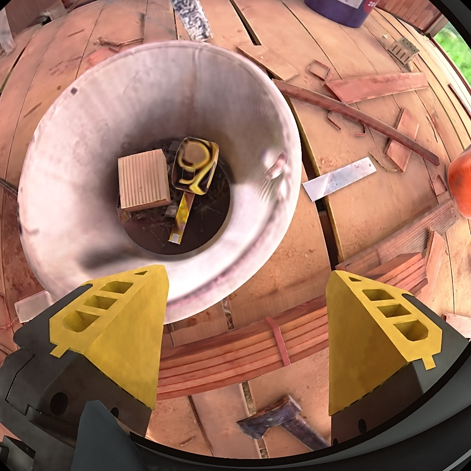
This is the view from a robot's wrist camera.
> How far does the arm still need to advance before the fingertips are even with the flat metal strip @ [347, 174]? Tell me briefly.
34.5 cm forward.
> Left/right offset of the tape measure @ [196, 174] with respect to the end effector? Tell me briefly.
7.0 cm left, more or less.
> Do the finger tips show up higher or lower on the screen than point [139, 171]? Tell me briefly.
In the photo, the finger tips appear lower than point [139, 171].
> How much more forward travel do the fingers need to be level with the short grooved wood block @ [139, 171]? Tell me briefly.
About 21.0 cm along the axis.
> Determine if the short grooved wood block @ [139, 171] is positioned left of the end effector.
yes
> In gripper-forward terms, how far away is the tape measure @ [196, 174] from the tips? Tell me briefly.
It's 20.9 cm.
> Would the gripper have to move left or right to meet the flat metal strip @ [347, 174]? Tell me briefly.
right
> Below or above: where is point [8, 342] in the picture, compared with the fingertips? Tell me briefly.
Point [8, 342] appears below the fingertips in the picture.
